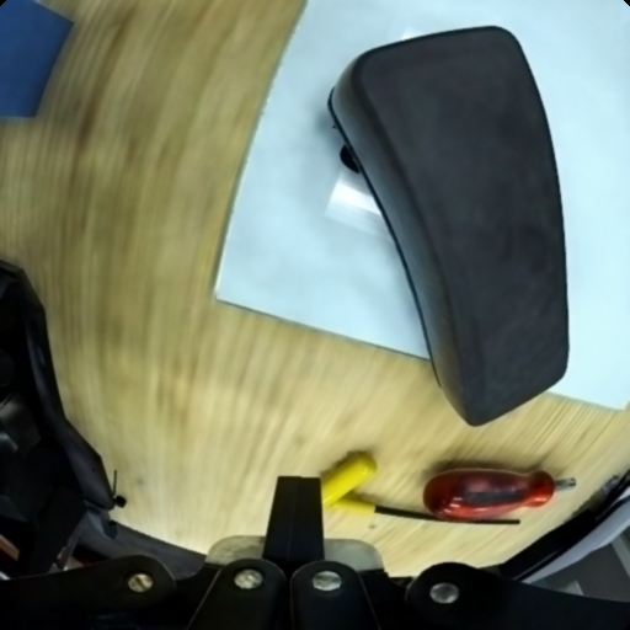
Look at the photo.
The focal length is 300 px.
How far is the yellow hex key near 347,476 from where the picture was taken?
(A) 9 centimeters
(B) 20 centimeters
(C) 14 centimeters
C
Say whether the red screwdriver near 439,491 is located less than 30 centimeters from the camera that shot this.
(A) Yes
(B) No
A
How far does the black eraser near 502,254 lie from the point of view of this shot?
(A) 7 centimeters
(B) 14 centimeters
A
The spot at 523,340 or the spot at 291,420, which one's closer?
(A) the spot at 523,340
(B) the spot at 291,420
A
